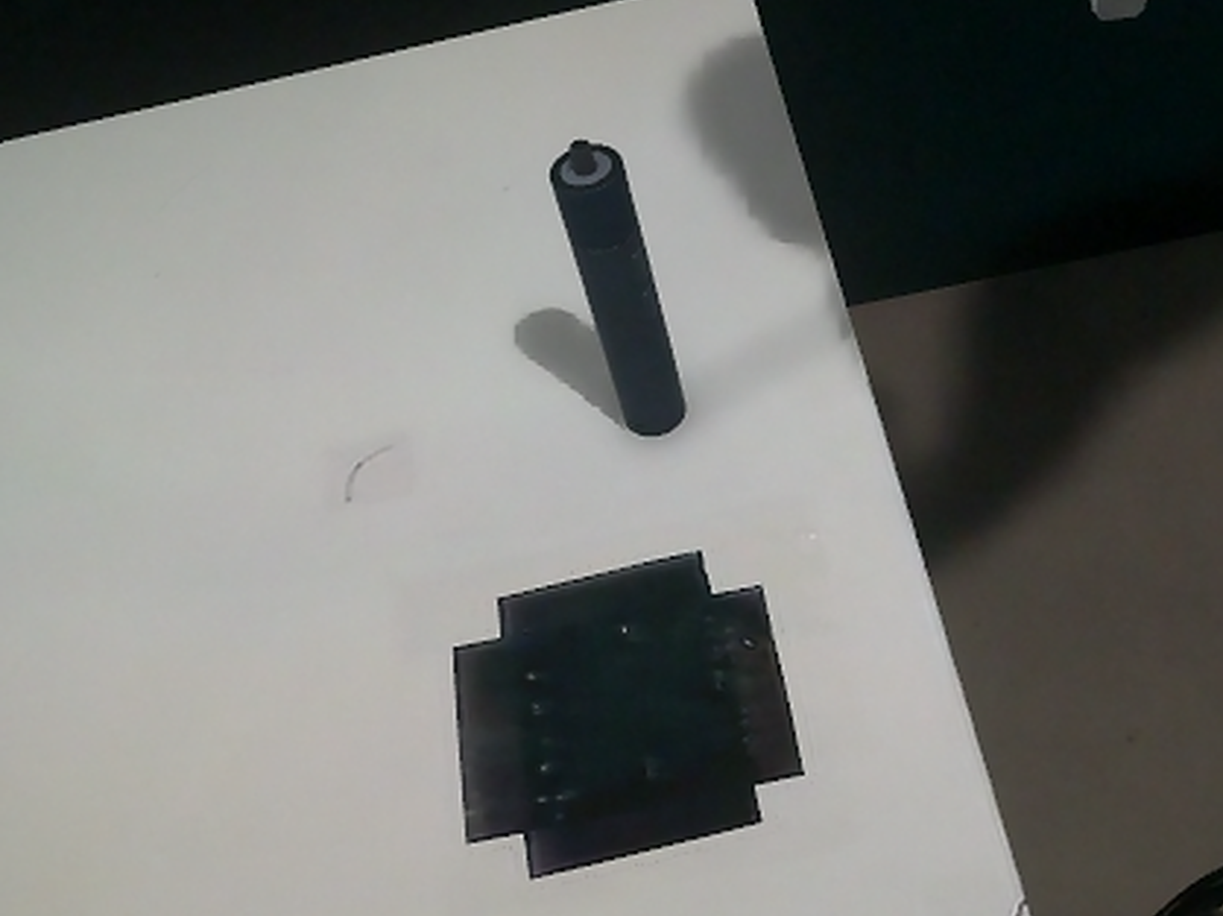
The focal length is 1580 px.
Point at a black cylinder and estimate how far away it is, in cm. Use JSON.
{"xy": [604, 206], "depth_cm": 70.5}
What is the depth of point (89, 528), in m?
0.842
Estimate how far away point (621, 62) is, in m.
1.045
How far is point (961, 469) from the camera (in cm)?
172.4
